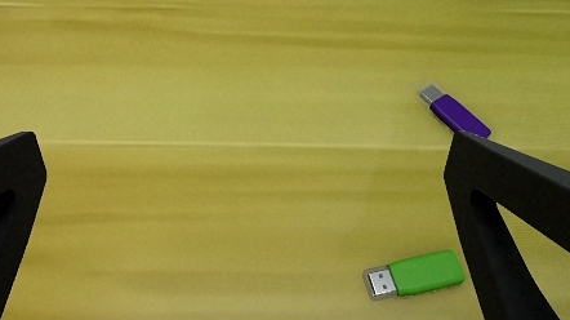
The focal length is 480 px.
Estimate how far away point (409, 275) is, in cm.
25.7
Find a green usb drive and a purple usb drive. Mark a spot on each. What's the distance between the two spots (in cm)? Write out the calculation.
Green usb drive: at (439, 271), depth ≈ 25.8 cm
Purple usb drive: at (450, 112), depth ≈ 32.1 cm
Difference in the image plane ≈ 9.2 cm
Depth difference = 32.1 - 25.8 = 6.3 cm
Total distance = √(difference in the image plane² + depth difference²) = √(9.2² + 6.3²) = 11.2 cm
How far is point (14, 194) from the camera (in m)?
0.104
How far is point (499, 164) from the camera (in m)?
0.092
